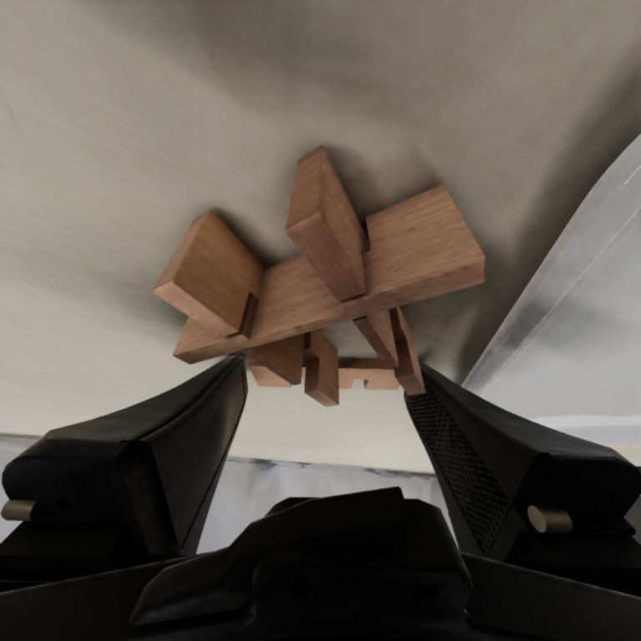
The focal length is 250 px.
What's the left-right and up-down distance between where the gripper is pointing and the spot at (x=571, y=415)? (in cm)
Right by 16.9 cm; down by 5.2 cm

What's the left-right and up-down distance between where the gripper is pointing and the spot at (x=77, y=401)? (in cm)
Left by 18.0 cm; down by 5.1 cm

What's the left-right and up-down distance between where the gripper is pointing and the spot at (x=121, y=406)? (in cm)
Left by 15.2 cm; down by 5.8 cm

The spot at (x=121, y=406): how far in front of the fingers, along the direction the hand points? (in cm)
About 4.7 cm

fingertips to the spot at (x=77, y=401), forward component along the gripper's axis only? (in cm)
About 4.4 cm

